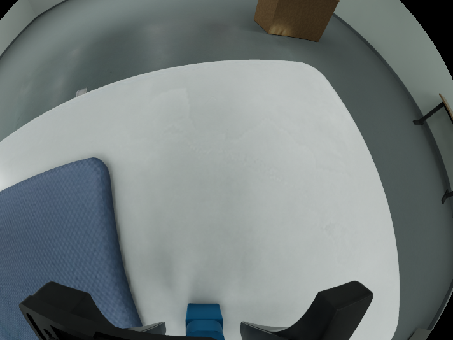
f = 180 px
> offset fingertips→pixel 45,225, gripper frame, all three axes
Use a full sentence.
Relative to the gripper's fingertips, pixel 45,225 is positioned 18.4 centimeters left, 6.8 centimeters up and 4.4 centimeters forward.
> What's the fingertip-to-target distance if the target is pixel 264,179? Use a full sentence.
The gap from the gripper tips to pixel 264,179 is around 16.4 centimeters.
